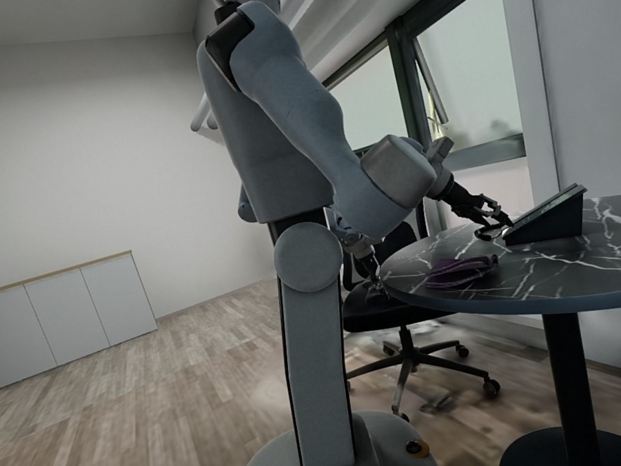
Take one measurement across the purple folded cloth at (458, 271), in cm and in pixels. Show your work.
Actual span ≈ 13.2 cm
Edge pixels: (426, 275), (495, 267)
Span in the image = √((495 − 426)² + (275 − 267)²) = 69 px
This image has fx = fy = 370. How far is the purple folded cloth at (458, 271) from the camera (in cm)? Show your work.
Depth = focal length × actual span ÷ span in the image = 370 × 13.2 ÷ 69 = 70.8 cm
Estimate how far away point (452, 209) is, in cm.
88.4
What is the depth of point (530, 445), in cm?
116.5
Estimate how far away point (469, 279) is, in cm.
70.7
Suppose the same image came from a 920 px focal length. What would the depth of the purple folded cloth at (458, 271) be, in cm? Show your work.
Depth = focal length × actual span ÷ span in the image = 920 × 13.2 ÷ 69 = 176.0 cm
